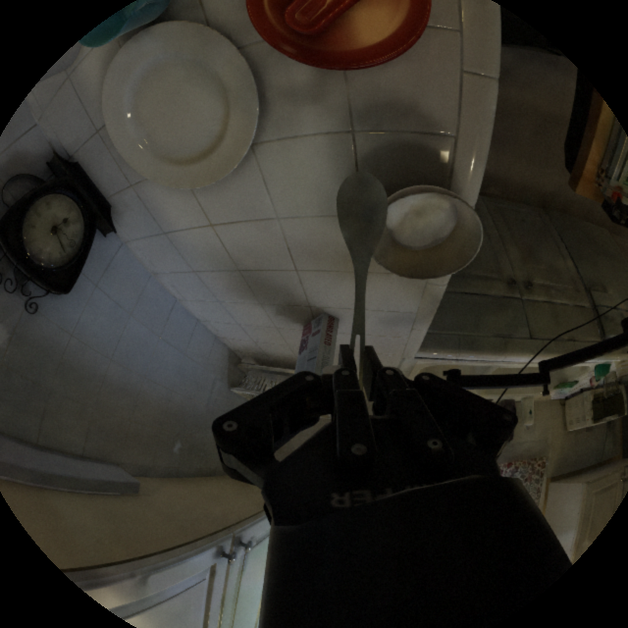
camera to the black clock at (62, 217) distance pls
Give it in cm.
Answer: Approx. 22.5 centimetres.
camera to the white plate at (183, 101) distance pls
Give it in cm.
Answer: Approx. 16.7 centimetres.
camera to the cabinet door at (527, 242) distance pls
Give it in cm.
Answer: Approx. 73.6 centimetres.
